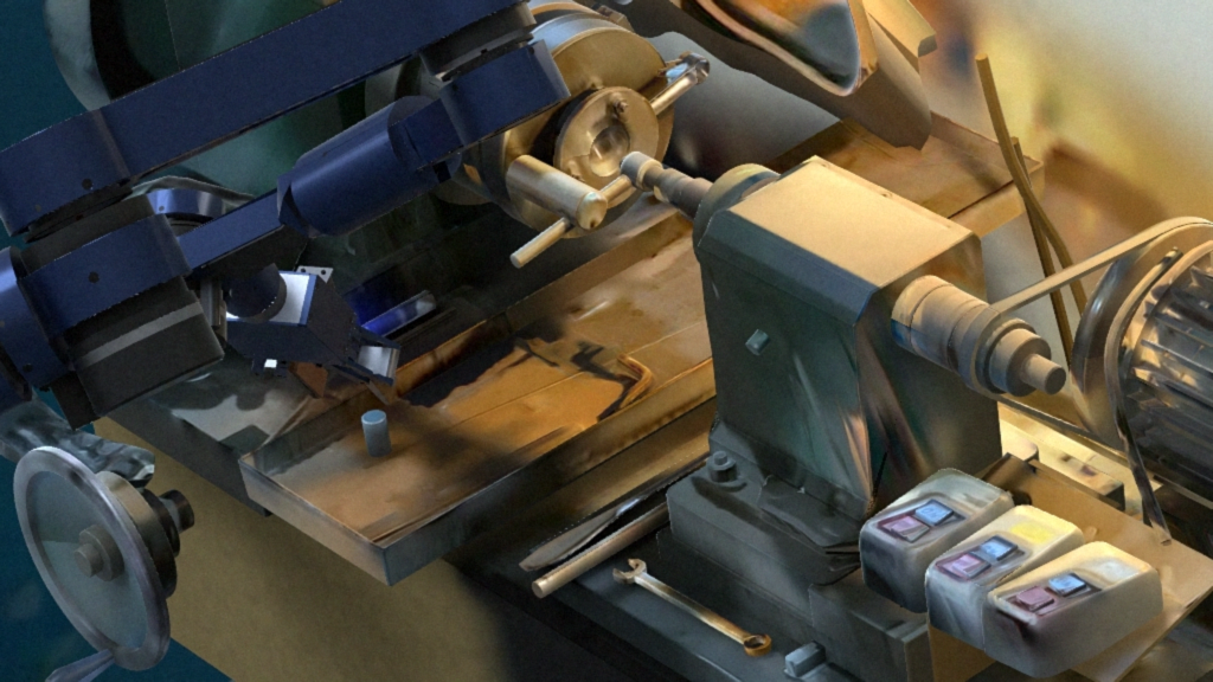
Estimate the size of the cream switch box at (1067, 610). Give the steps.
Physical size ≈ 12.3 cm
Edge pixels: (985, 652), (1154, 568)
Size in the image = √((1154 - 985)² + (652 - 568)²) = 189 px
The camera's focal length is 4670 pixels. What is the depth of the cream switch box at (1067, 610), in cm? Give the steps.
Distance from the camera = focal length · physical size / size in the image = 4670 · 12.3 / 189 = 303.9 cm
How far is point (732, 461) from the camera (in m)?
3.330
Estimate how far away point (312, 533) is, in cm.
343.7
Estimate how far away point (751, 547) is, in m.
3.260
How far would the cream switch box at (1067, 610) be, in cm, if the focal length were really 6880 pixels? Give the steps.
Distance from the camera = focal length · physical size / size in the image = 6880 · 12.3 / 189 = 447.7 cm
